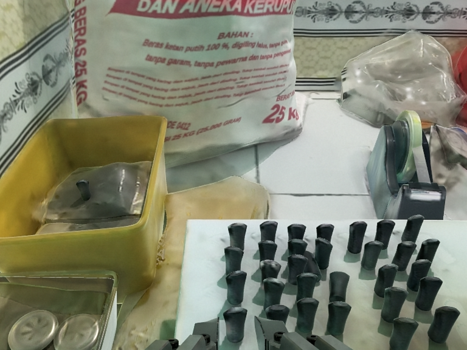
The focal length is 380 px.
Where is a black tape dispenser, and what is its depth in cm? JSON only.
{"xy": [408, 150], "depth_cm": 47.9}
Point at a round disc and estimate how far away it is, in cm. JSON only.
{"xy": [45, 330], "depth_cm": 31.2}
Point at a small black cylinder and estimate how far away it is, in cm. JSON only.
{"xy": [238, 327], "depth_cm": 22.2}
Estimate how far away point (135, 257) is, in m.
0.348
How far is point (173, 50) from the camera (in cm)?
45.7
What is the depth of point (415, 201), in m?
0.431
